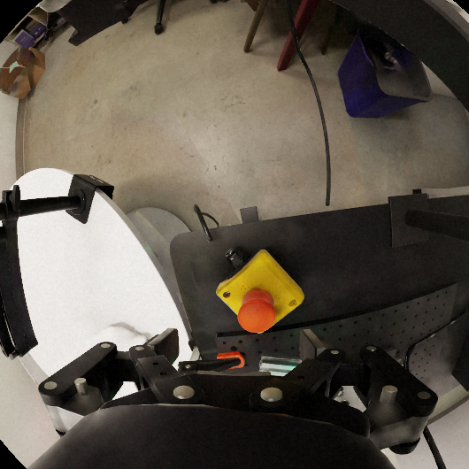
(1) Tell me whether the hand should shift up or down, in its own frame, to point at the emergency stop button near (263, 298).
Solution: Up.
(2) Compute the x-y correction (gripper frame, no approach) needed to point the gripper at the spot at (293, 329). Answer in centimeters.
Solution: 7.2 cm to the right; 4.6 cm down.
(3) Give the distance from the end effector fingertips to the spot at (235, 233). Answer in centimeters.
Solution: 15.7 cm.
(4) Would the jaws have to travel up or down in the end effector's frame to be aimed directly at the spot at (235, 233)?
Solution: Up.
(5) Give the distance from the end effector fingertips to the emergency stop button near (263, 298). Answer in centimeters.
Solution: 6.2 cm.
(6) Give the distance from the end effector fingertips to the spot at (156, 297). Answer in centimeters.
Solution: 30.2 cm.
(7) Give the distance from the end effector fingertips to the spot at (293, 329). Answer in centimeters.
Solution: 17.2 cm.
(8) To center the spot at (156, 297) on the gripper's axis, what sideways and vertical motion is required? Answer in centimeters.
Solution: 17.4 cm to the left; 2.0 cm down.
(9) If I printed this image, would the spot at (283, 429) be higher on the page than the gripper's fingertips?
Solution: No.
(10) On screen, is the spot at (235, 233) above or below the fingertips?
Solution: Above.
